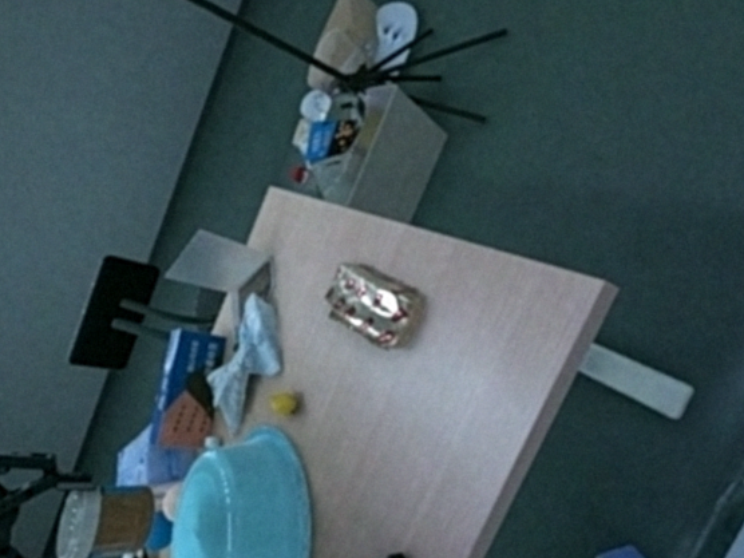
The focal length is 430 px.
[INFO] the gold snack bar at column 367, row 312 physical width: 3 inches
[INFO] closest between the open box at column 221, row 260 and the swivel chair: the open box
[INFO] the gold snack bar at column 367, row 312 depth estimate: 19 inches
